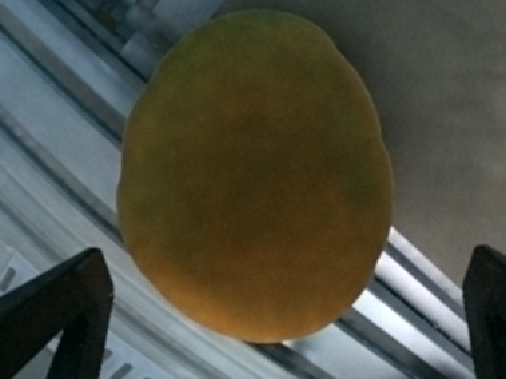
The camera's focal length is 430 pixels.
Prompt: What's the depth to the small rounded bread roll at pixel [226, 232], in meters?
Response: 0.091m

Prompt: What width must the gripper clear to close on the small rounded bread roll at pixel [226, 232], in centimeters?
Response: 6.2cm

